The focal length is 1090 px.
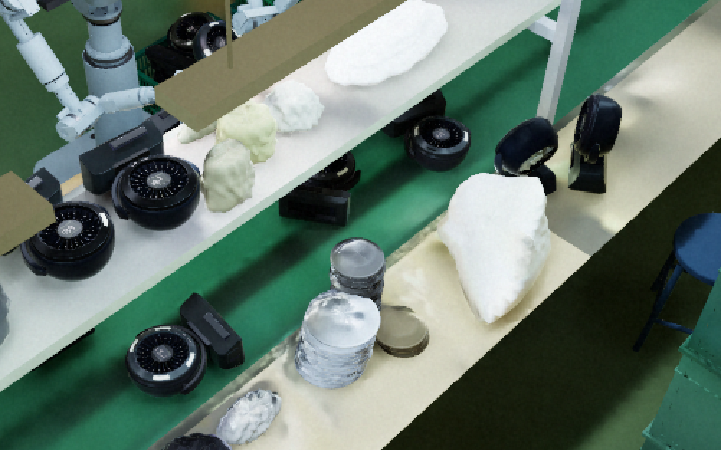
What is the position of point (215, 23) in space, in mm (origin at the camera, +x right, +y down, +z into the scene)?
(-524, -727, 3918)

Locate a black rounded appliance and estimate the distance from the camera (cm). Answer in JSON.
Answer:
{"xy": [147, 363], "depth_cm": 272.0}

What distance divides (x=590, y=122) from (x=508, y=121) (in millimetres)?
421

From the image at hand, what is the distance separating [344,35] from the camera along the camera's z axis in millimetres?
1914

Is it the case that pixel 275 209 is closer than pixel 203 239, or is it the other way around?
pixel 203 239

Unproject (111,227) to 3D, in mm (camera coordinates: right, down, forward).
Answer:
(-536, 6, 2332)

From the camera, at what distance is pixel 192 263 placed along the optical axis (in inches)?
118.70

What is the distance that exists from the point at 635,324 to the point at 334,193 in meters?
1.390

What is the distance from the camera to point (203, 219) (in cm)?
248.4

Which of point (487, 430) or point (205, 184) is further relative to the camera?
point (487, 430)

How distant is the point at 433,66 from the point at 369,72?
0.642ft

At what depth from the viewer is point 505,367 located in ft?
12.221

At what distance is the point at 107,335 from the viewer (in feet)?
9.286

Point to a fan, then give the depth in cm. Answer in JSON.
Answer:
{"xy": [118, 163], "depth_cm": 246.8}

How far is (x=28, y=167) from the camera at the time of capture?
4277 mm

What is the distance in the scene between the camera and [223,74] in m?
1.787

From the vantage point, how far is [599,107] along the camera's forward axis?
3.119 metres

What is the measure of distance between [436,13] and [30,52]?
1097 mm

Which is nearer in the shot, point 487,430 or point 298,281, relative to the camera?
point 298,281
